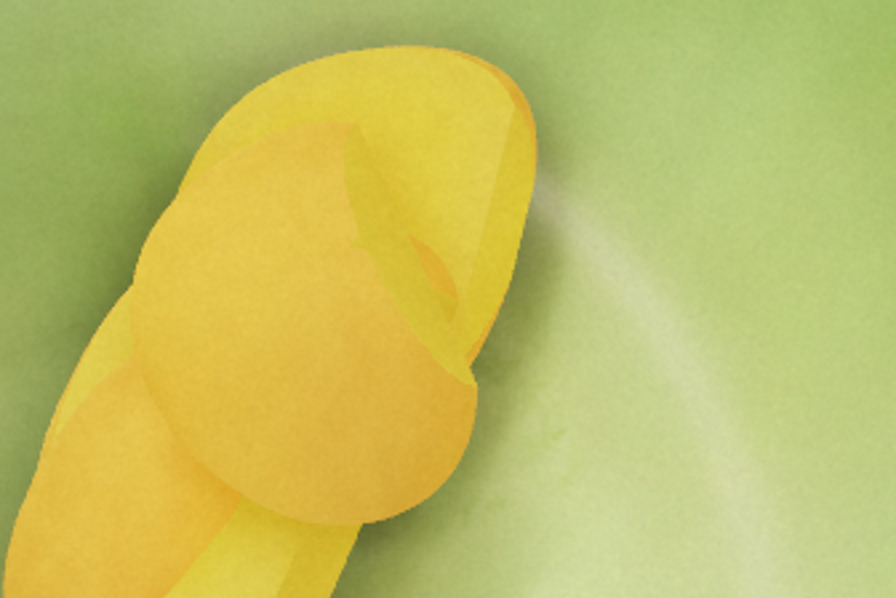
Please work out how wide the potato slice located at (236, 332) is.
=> 29 millimetres
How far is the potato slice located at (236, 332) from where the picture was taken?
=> 84 millimetres
